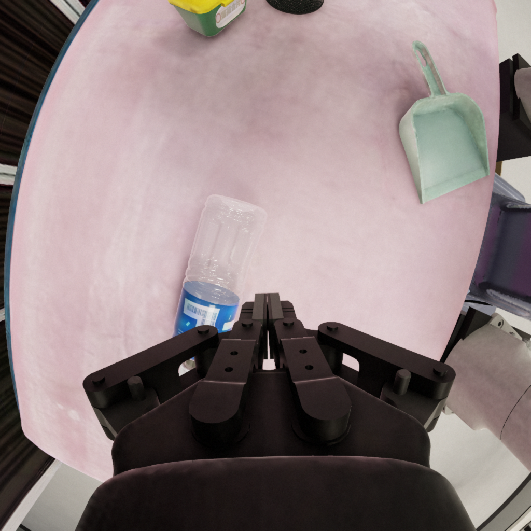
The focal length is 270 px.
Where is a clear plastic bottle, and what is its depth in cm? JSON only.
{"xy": [234, 219], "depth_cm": 24.3}
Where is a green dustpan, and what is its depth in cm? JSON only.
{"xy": [448, 163], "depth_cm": 29.3}
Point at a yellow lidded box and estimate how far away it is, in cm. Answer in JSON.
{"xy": [198, 21], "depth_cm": 22.2}
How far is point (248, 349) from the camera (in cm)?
8.7
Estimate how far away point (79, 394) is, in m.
0.34
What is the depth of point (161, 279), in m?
0.31
